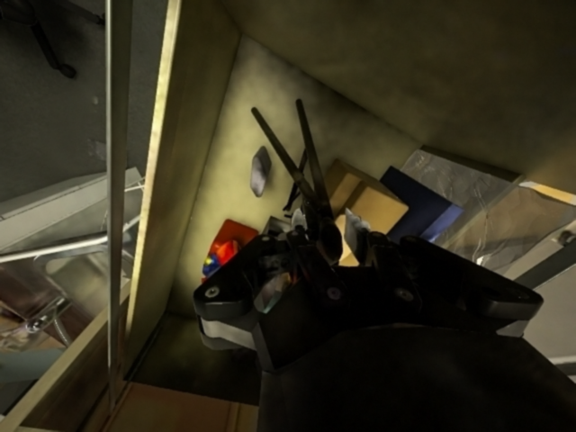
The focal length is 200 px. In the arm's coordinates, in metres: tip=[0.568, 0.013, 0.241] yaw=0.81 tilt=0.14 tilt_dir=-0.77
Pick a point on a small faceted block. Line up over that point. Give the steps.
Small faceted block: pixel (257, 178)
Spot straight below the gripper: (307, 164)
Offset right in the picture ≈ -0.073 m
Offset up in the picture ≈ 0.005 m, after correcting for the viewing angle (in raw pixels, the point is below the landing spot)
Picture right, in the arm's axes = (cos(yaw), sin(yaw)) = (cos(0.81), sin(0.81)) = (0.689, 0.724)
Picture up, in the arm's axes = (-sin(yaw), cos(yaw)) = (-0.724, 0.689)
Move = offset right × picture right + offset up × picture up = -0.073 × (0.689, 0.724) + 0.005 × (-0.724, 0.689) = (-0.054, -0.049) m
Goal = tip + move = (0.568, 0.013) + (-0.054, -0.049) = (0.514, -0.036) m
Length of the move = √((-0.054)² + (-0.049)²) = 0.073 m
Already lined up (within 0.02 m)? 0.073 ≥ 0.02, so no
